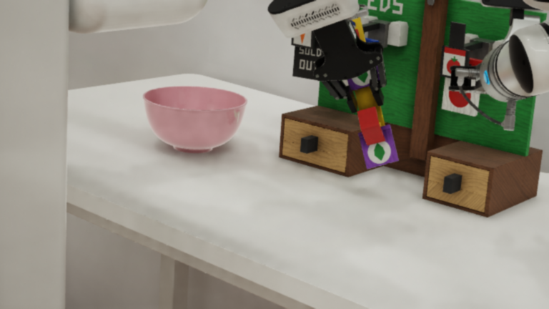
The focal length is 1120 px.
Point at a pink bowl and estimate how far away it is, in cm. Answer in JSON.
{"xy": [184, 125], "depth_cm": 153.3}
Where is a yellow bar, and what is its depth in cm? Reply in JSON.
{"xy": [373, 129], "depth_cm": 139.4}
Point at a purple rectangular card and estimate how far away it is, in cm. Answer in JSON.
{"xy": [373, 155], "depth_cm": 140.7}
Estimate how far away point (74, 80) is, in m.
2.381
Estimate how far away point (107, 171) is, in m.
1.478
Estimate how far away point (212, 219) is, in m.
1.322
